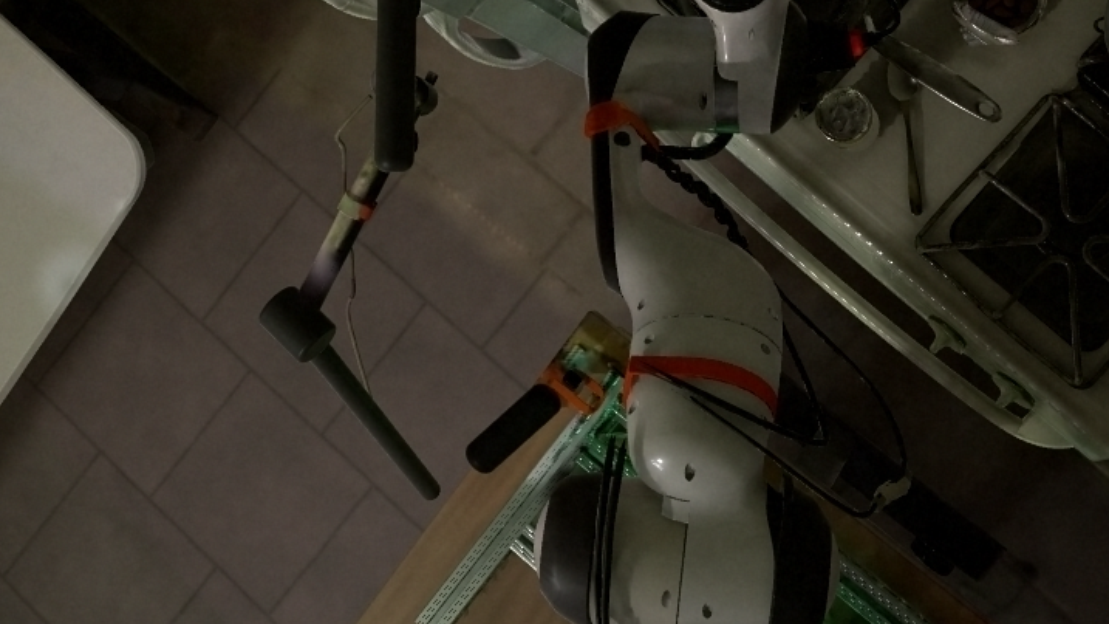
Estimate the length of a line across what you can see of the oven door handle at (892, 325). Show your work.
Actual span ≈ 50.0 cm
Edge pixels: (694, 173), (1053, 448)
Apparent span = √((1053 − 694)² + (448 − 173)²) = 452 px
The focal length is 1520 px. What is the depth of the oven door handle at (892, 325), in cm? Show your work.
Depth = focal length × actual span ÷ apparent span = 1520 × 50.0 ÷ 452 = 168.1 cm
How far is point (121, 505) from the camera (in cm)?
275.4
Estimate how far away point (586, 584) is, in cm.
106.1
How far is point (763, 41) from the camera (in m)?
1.196
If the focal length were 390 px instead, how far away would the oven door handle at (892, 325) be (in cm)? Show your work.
Depth = focal length × actual span ÷ apparent span = 390 × 50.0 ÷ 452 = 43.1 cm
